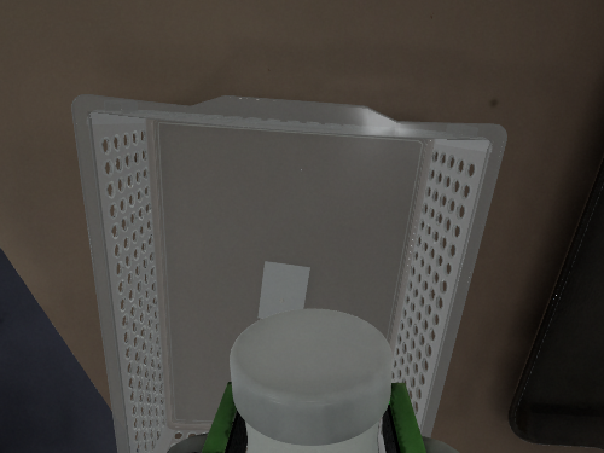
(1) depth of the surface at <593, 400> relative to the surface at <481, 63>, how much more
Measure in inches. A rough figure will do.
Solution: 3 in
(2) What's the straight distance from the white plastic basket near <356, 195> over to the surface at <550, 185> in inches? A rough figure will do.
Solution: 6 in
(3) What is the depth value of the white plastic basket near <356, 195> in inches? A rough figure will do.
Solution: 11 in
(4) What depth would a depth sensor at the camera report for the surface at <550, 185> in inches? A rough figure will do.
Solution: 11 in
